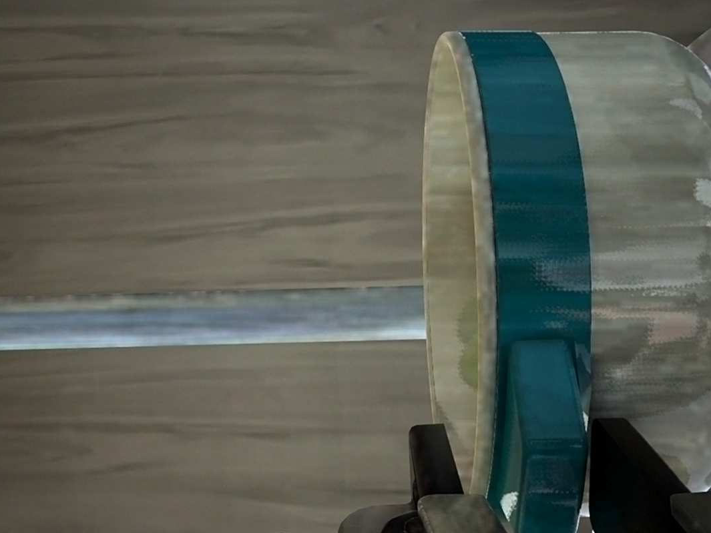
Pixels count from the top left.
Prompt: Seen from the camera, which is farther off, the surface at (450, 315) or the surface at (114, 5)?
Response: surface at (114, 5)

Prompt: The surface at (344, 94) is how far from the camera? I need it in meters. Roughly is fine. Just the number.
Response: 1.5

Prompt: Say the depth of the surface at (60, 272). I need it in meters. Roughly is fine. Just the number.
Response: 1.5

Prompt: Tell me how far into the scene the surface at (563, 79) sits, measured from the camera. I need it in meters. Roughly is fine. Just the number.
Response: 0.2

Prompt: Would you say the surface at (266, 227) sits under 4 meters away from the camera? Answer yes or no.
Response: Yes.

